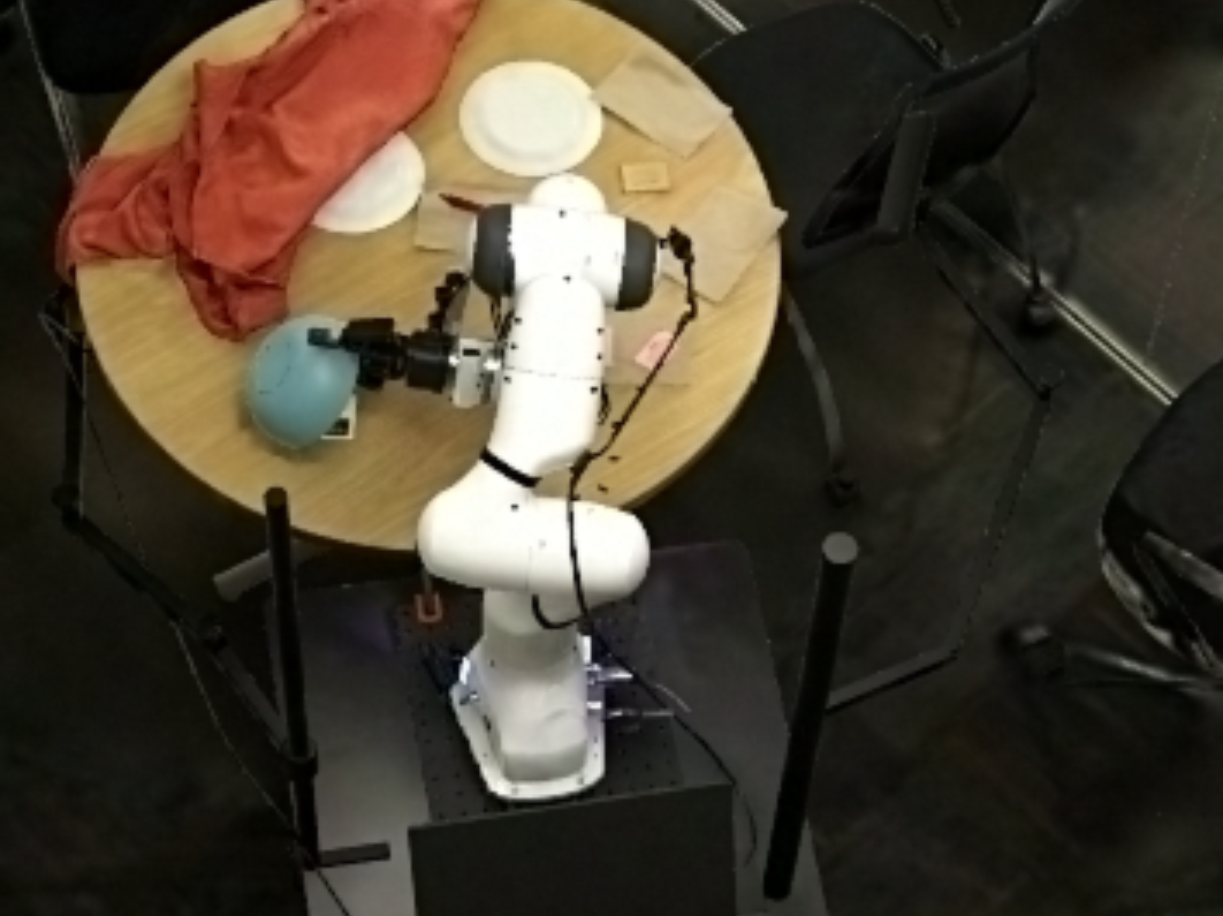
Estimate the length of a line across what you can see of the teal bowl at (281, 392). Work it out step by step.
Real span ≈ 16.8 cm
Opposite edges: (272, 438), (332, 318)
Span in the image = √((332 - 272)² + (438 - 318)²) = 134 px
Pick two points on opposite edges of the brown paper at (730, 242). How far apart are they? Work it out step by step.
Real span ≈ 10.4 cm
Opposite edges: (694, 214), (752, 260)
Span in the image = √((752 - 694)² + (260 - 214)²) = 74 px
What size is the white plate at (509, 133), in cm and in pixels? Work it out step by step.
Real span ≈ 18.7 cm
Opposite edges: (460, 119), (600, 119)
Span in the image = 600 - 460 = 140 px
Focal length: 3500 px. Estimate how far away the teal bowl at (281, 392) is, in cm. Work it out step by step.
Depth = focal length × real span / span in the image = 3500 × 16.8 / 134 = 438.8 cm
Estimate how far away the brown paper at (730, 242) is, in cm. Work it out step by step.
Depth = focal length × real span / span in the image = 3500 × 10.4 / 74 = 491.9 cm
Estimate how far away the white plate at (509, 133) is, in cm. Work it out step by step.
Depth = focal length × real span / span in the image = 3500 × 18.7 / 140 = 467.5 cm
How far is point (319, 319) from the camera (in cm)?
438.0
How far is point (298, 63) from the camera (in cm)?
465.1
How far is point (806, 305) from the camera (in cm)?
549.6
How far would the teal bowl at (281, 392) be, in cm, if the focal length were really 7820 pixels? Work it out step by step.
Depth = focal length × real span / span in the image = 7820 × 16.8 / 134 = 980.4 cm
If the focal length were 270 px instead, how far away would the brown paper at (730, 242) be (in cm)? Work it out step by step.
Depth = focal length × real span / span in the image = 270 × 10.4 / 74 = 37.9 cm
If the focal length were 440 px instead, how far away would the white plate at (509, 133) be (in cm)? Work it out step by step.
Depth = focal length × real span / span in the image = 440 × 18.7 / 140 = 58.8 cm
